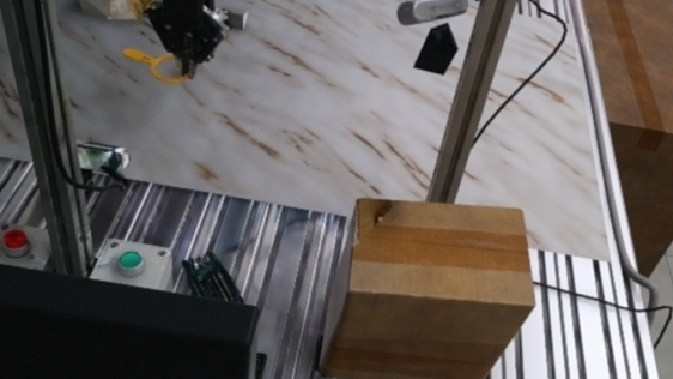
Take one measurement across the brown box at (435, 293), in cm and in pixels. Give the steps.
Physical span ≈ 22.1 cm
Edge pixels: (332, 287), (535, 300)
Span in pixels = √((535 - 332)² + (300 - 287)²) = 203 px
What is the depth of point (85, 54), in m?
1.170
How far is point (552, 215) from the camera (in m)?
1.096
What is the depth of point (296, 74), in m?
1.229
